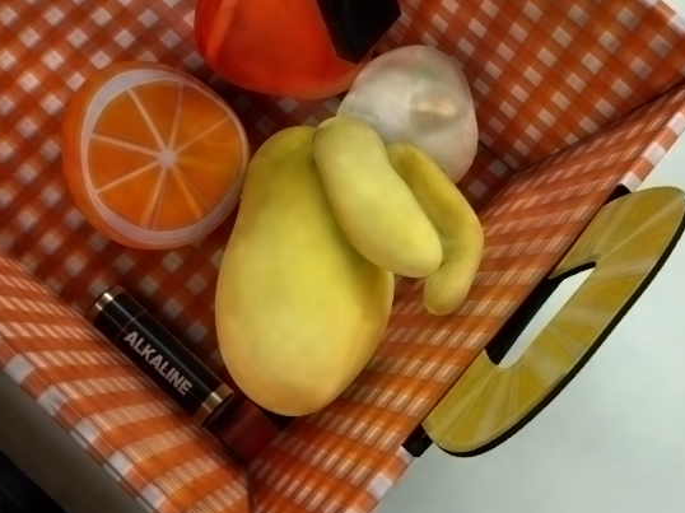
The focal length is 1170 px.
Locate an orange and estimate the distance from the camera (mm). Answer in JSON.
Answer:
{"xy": [171, 154], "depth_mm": 329}

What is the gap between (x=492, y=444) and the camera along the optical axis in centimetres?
24.1

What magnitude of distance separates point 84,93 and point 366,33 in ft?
0.268

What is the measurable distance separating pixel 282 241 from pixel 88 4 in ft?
0.428

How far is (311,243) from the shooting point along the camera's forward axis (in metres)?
0.298

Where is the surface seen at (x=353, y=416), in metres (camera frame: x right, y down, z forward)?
(0.003, 0.042, 0.307)

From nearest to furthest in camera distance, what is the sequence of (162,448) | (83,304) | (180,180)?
(162,448)
(180,180)
(83,304)

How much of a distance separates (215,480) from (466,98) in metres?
0.130

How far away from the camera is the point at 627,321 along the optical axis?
1.349 ft

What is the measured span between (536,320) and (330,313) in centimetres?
13.1

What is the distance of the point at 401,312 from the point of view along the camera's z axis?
13.72 inches

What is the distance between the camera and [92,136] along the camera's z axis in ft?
1.078

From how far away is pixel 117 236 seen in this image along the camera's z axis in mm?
338

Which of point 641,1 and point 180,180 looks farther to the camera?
point 180,180

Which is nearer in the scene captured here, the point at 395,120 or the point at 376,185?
the point at 376,185

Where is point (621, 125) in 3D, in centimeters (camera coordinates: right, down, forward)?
(7.7, -3.6, 32.5)

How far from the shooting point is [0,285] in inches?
11.89

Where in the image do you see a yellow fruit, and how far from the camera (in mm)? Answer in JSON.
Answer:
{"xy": [284, 346], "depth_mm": 291}

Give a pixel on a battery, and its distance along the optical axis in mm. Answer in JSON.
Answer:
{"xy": [115, 303], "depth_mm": 346}

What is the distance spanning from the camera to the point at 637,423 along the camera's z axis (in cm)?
39.3
